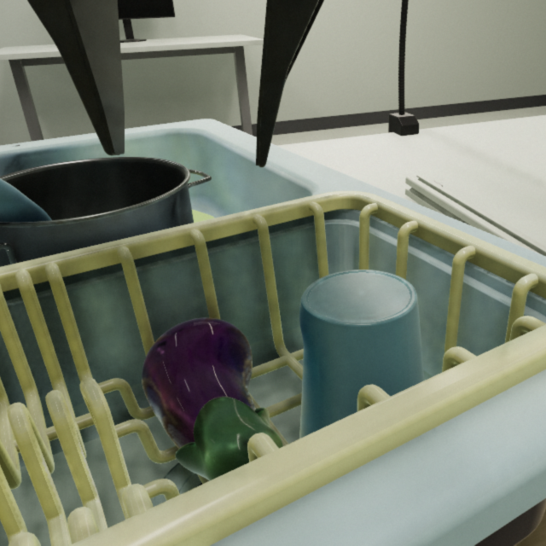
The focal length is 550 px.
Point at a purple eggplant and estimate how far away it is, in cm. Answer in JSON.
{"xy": [200, 392], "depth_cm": 16.2}
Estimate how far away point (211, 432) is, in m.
0.149
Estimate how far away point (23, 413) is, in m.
0.131
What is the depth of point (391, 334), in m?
0.145
